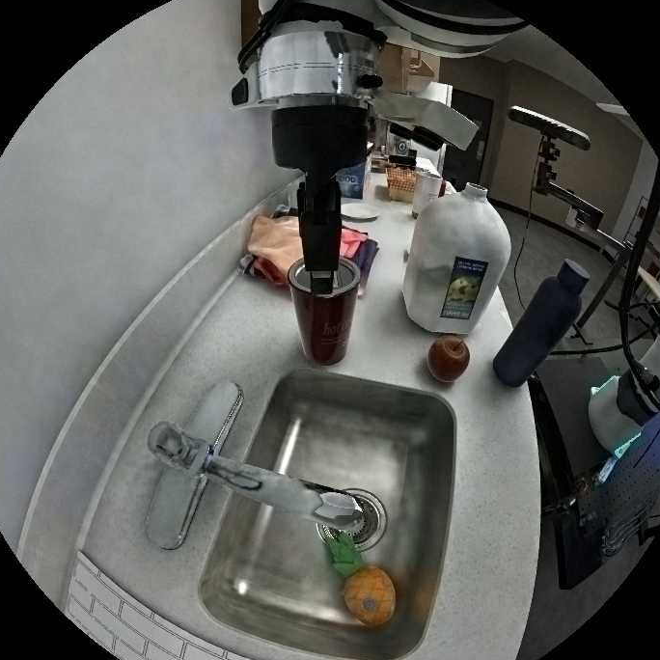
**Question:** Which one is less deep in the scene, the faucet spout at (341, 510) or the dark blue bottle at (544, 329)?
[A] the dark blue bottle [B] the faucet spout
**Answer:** [B]

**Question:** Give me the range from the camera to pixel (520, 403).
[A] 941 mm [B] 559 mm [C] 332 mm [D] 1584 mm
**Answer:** [C]

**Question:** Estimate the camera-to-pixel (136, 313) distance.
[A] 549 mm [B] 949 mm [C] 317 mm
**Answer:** [C]

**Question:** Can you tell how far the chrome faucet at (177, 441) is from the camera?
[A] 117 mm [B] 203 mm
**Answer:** [B]

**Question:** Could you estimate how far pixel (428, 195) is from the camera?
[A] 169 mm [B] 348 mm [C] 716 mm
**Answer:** [C]

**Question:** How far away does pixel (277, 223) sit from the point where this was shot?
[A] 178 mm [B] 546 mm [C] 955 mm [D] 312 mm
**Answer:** [B]

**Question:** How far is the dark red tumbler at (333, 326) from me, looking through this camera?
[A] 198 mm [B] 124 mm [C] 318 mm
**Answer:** [C]

